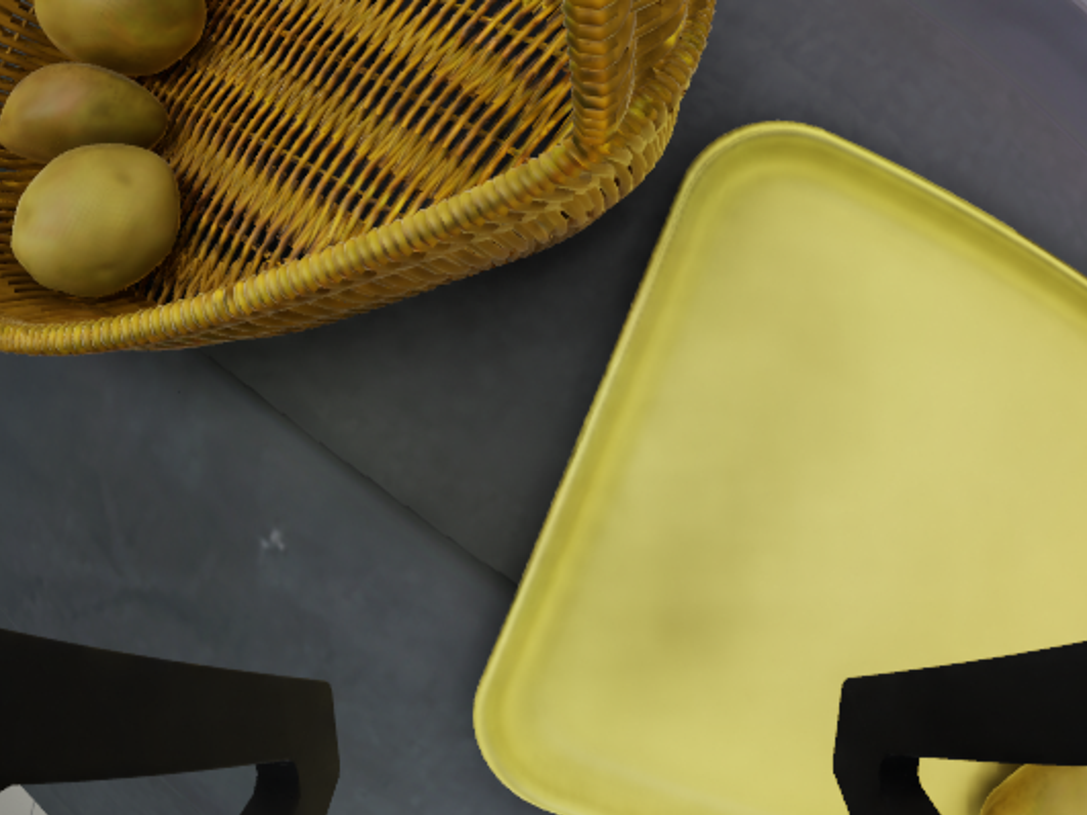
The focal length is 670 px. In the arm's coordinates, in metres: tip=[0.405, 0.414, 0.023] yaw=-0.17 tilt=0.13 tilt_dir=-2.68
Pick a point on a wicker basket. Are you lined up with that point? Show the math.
Wicker basket: pixel (645, 46)
Spot straight below the gripper: (617, 551)
Offset right in the image ≈ 0.007 m
Offset up in the image ≈ 0.099 m
Image right, in the arm's axes = (cos(yaw), sin(yaw)) = (cos(-0.17), sin(-0.17)) = (0.986, -0.169)
Image up, in the arm's axes = (-sin(yaw), cos(yaw)) = (0.169, 0.986)
Move = offset right × image right + offset up × image up = 0.007 × (0.986, -0.169) + 0.099 × (0.169, 0.986) = (0.024, 0.096) m
Goal = tip + move = (0.405, 0.414) + (0.024, 0.096) = (0.429, 0.510) m
Length of the move = √(0.024² + 0.096²) = 0.099 m
Lined up (within 0.02 m)? 0.099 ≥ 0.02, so no
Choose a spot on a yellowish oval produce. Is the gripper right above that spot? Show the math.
Yellowish oval produce: pixel (74, 203)
Spot straight below the gripper: (617, 551)
Offset right in the image ≈ -0.154 m
Offset up in the image ≈ 0.107 m
Image right, in the arm's axes = (cos(yaw), sin(yaw)) = (cos(-0.17), sin(-0.17)) = (0.986, -0.169)
Image up, in the arm's axes = (-sin(yaw), cos(yaw)) = (0.169, 0.986)
Move = offset right × image right + offset up × image up = -0.154 × (0.986, -0.169) + 0.107 × (0.169, 0.986) = (-0.134, 0.132) m
Goal = tip + move = (0.405, 0.414) + (-0.134, 0.132) = (0.271, 0.546) m
Length of the move = √((-0.134)² + 0.132²) = 0.188 m
Lined up (within 0.02 m)? 0.188 ≥ 0.02, so no
